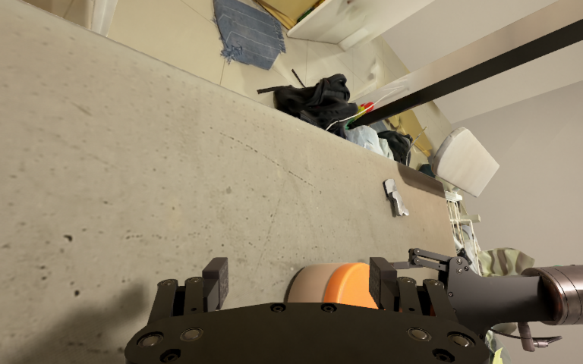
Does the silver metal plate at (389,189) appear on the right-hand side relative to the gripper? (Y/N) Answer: Y.
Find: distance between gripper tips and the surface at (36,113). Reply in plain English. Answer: The gap between the jaw tips and the surface at (36,113) is about 18.0cm.
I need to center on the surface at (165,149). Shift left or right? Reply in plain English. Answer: The surface at (165,149) lies to the gripper's left.
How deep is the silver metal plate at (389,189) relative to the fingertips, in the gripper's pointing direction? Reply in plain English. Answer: The fingertips would draw even with the silver metal plate at (389,189) after a forward move of 33.2cm.
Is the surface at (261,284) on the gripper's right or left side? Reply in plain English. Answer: To grasp the surface at (261,284), the jaws have to slide left.
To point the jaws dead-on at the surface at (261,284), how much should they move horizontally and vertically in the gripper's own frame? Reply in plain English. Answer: In the gripper frame, pointing the fingers straight at the surface at (261,284) calls for a shift of 3.0cm left and 5.4cm down.
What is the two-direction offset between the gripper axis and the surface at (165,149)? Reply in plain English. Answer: The in-plane displacement from the gripper axis to the surface at (165,149) amounts to 10.1cm left and 6.6cm up.
